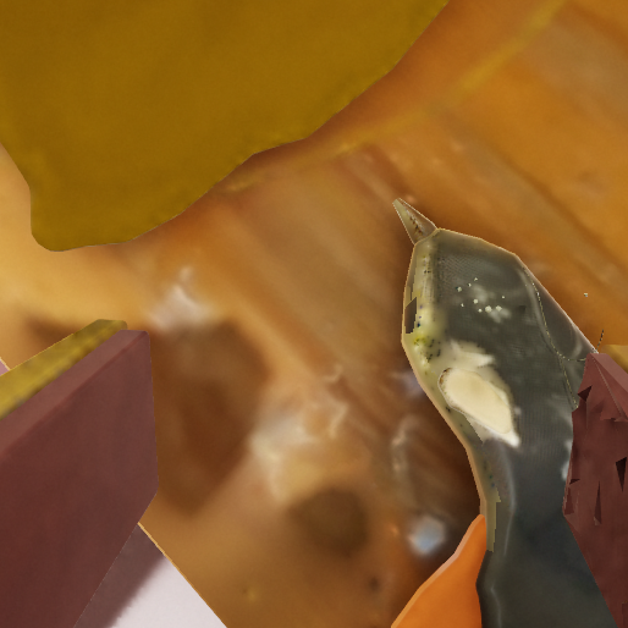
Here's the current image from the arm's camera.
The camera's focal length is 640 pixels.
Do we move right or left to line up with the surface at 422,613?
Right.
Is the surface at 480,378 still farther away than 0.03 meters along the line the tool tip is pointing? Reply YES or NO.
YES.
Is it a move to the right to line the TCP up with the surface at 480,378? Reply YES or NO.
YES.
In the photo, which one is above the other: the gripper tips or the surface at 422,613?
The gripper tips.
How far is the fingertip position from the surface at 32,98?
0.150 meters.
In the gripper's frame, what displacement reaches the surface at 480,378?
Right 0.026 meters, then down 0.021 meters, then forward 0.068 meters.
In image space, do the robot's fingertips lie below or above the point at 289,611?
Above.
